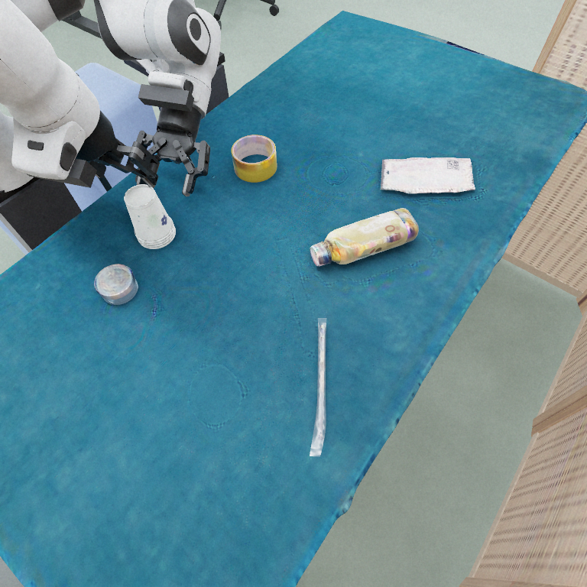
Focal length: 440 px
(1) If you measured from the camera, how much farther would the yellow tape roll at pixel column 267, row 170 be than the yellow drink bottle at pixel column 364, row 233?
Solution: Roughly 140 millimetres farther from the camera.
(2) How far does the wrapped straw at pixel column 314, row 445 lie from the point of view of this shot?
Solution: 627 millimetres or so.
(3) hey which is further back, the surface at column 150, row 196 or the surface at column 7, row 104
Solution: The surface at column 150, row 196 is the more distant one.
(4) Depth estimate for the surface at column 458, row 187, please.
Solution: Estimated at 867 millimetres.
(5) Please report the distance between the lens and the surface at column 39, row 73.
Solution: Maybe 455 millimetres.
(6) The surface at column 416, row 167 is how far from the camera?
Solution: Depth: 898 millimetres.
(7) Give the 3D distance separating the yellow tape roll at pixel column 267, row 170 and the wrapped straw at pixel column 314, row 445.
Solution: Approximately 543 millimetres.
